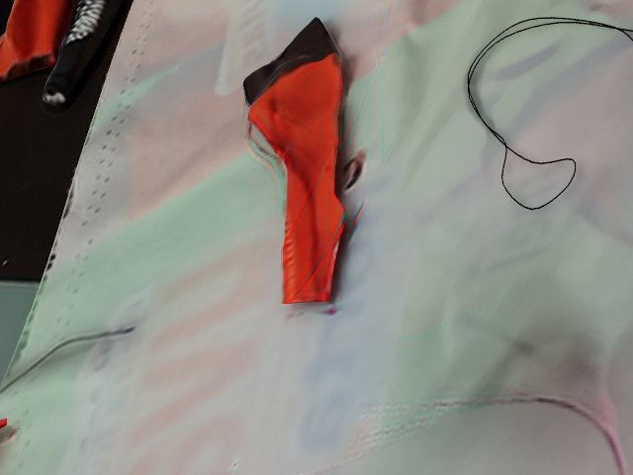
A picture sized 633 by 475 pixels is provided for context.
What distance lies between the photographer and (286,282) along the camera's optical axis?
372 millimetres

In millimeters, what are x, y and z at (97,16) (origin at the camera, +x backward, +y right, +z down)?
(-510, -58, -58)

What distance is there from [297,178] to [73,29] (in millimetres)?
141

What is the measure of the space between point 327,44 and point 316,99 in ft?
0.066

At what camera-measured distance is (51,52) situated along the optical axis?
51.5 cm

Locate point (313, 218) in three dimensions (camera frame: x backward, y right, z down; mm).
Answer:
(-380, -1, -4)

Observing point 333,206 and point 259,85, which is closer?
point 333,206

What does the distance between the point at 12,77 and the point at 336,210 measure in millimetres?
185

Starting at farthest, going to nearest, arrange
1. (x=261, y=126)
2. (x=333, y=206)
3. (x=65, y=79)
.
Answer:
(x=65, y=79), (x=261, y=126), (x=333, y=206)

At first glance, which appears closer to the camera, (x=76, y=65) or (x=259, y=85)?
(x=259, y=85)

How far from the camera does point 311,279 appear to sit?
367mm

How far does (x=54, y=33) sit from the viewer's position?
1.684 feet

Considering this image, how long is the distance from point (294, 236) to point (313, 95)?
0.042m

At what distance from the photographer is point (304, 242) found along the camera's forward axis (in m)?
0.377

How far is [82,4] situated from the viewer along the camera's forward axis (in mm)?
516

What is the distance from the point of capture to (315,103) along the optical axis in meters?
0.408

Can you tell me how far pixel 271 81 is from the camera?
418mm
